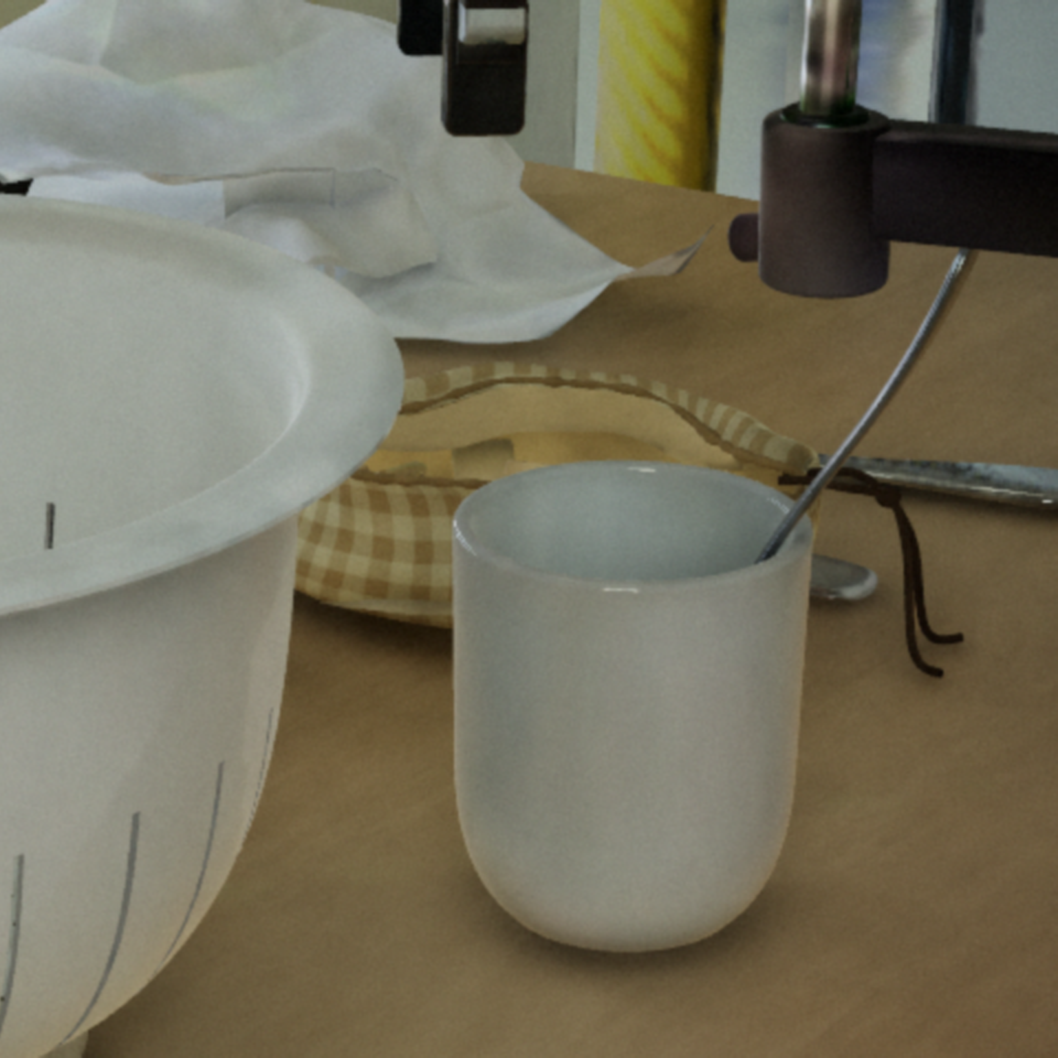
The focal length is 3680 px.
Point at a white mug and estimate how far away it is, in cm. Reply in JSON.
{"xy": [657, 781], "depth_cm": 82.9}
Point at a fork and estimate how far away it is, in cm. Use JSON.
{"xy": [860, 580], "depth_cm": 106.8}
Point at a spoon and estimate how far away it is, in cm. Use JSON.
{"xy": [904, 369], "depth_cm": 80.7}
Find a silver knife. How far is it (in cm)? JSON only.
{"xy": [915, 474], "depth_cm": 114.6}
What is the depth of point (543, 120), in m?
2.208
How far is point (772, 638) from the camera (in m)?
0.829
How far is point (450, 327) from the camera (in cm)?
129.4
